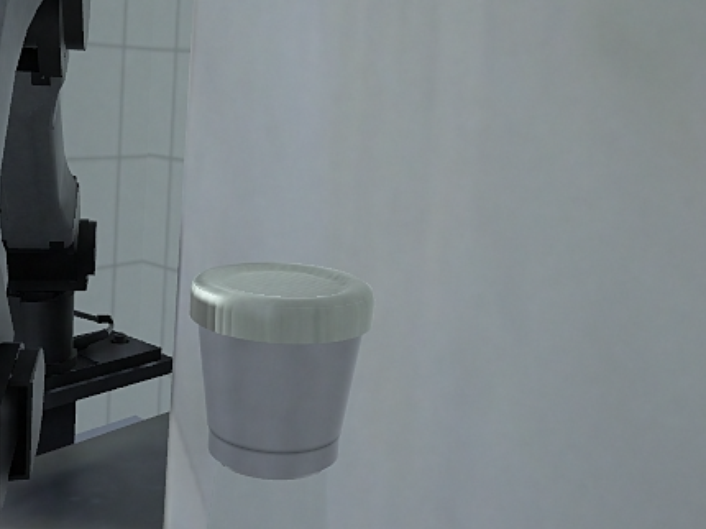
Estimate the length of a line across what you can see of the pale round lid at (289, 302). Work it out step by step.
True span ≈ 6.2 cm
Endpoints: (190, 302), (373, 302)
Span in the image = 373 − 190 = 183 px
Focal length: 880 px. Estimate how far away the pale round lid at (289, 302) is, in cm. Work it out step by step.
Distance = focal length × true span / span in the image = 880 × 6.2 / 183 = 29.8 cm
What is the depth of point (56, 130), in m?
0.545
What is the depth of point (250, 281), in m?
0.310
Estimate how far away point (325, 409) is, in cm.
29.2
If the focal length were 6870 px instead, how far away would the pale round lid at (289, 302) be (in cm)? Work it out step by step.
Distance = focal length × true span / span in the image = 6870 × 6.2 / 183 = 232.8 cm
